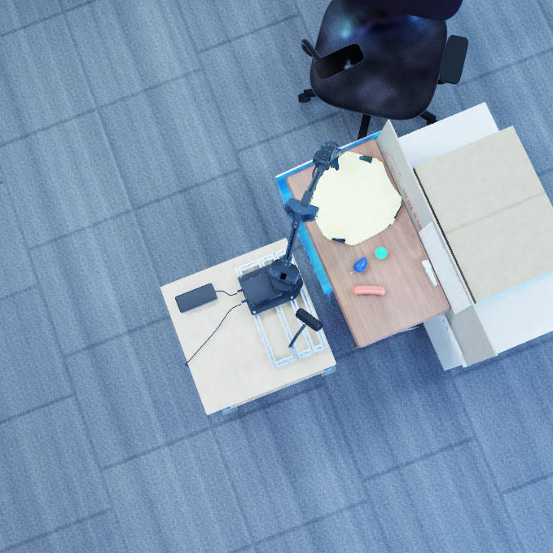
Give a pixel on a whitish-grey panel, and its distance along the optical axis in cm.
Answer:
(432, 240), 279.2 cm

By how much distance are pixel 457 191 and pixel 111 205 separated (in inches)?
62.63

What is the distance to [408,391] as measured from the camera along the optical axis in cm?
344.2

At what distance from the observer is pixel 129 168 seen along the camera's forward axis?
3.66 meters

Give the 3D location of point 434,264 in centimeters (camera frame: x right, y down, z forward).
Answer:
(54.2, -4.2, 284.8)

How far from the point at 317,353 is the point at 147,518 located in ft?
3.69

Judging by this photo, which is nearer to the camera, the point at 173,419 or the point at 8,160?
the point at 173,419

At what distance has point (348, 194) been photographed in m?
2.92

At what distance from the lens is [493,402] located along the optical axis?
3415mm

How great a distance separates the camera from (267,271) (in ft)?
9.40

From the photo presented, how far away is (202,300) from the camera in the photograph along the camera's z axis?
2896 millimetres

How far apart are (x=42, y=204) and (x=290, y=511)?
169.6 centimetres

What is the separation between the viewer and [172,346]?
11.569 feet

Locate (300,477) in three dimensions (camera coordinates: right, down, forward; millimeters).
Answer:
(100, 824, 3411)

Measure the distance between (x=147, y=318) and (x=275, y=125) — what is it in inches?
39.91

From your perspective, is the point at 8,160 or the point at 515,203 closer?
the point at 515,203

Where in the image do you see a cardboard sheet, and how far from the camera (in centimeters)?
(417, 205), 281.4 centimeters

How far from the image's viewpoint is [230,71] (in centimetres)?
370.9

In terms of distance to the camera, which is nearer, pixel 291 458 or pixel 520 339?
pixel 520 339
